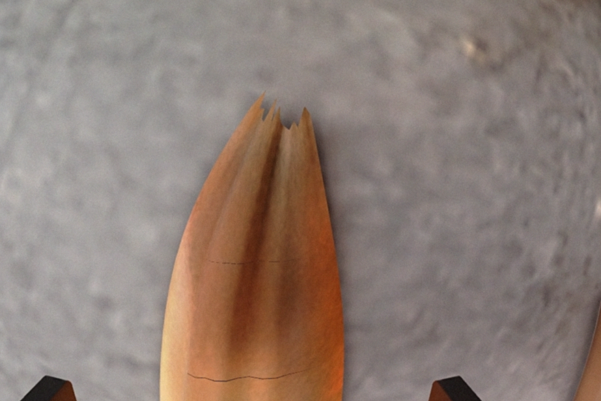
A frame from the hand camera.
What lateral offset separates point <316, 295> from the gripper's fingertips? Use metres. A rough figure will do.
Roughly 0.02 metres right for point <316, 295>.
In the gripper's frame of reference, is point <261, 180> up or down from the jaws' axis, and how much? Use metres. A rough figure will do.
It's 0.06 metres up in the gripper's frame.
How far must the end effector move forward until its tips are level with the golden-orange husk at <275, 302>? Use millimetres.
About 38 millimetres, forward only.
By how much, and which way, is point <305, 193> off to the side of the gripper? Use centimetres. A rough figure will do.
It comes to 2 centimetres right.
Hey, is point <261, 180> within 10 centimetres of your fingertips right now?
Yes
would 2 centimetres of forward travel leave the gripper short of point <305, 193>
Yes
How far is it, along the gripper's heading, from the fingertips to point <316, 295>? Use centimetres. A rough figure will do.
Roughly 4 centimetres ahead of the tips.
